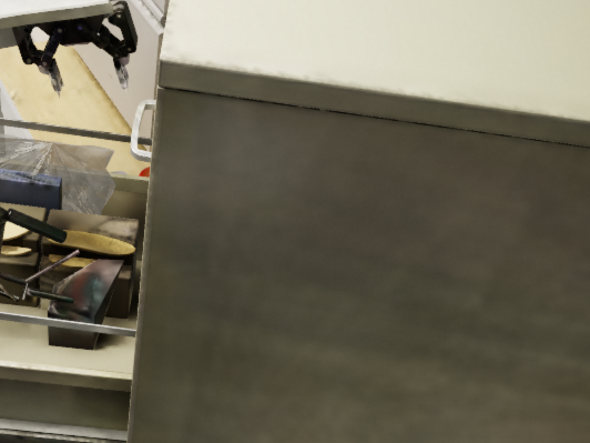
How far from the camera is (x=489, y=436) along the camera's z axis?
3.464 ft

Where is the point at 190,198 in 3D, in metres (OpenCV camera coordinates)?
(-0.090, -0.020, 0.777)

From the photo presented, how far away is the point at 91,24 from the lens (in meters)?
1.091

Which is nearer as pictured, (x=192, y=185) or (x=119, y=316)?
(x=192, y=185)

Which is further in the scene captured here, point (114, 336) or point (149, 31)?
point (149, 31)

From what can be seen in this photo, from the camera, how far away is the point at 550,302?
87.7 centimetres

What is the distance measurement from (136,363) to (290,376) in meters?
0.164

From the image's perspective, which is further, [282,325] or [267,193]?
[282,325]

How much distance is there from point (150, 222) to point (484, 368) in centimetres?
39.5

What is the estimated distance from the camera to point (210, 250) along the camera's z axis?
82.5cm

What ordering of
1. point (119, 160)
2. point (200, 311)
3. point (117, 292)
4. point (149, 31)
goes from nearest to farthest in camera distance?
point (200, 311) → point (117, 292) → point (149, 31) → point (119, 160)

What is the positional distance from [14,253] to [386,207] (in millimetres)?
614

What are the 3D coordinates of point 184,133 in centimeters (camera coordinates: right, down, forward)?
(-8.9, -7.1, 72.5)

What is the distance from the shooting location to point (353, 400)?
1002 mm

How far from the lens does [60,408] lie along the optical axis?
1.075m

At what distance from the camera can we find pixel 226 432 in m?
1.053

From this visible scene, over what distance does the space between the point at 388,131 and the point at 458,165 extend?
0.071m

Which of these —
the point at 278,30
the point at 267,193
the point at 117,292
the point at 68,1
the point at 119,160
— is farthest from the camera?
the point at 119,160

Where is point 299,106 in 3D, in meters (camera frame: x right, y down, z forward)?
(0.004, -0.090, 0.707)

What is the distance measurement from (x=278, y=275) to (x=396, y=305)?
4.82 inches

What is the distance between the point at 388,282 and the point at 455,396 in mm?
213

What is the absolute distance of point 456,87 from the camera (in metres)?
0.714

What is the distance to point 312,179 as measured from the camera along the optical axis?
29.95 inches
